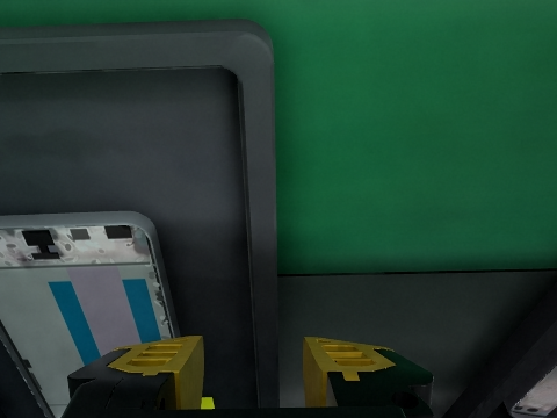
distance camera the long dark bar near <527, 340>
Use cm. Digits only. 21.8
Please give distance of the long dark bar near <527, 340> from point <339, 136>. Use cm. Digits only. 13.3
i need the depth for point <202, 333>
Use cm. Digits only. 21.8
Could you estimate how far point <339, 136> is from the camera? Use cm. Digits only. 16.5
What is the Euclidean distance between point <369, 376> and point <301, 158>? Use cm. Digits only. 8.0
At what distance from the camera does point <7, 6> appear? Use cm. Digits only. 13.6
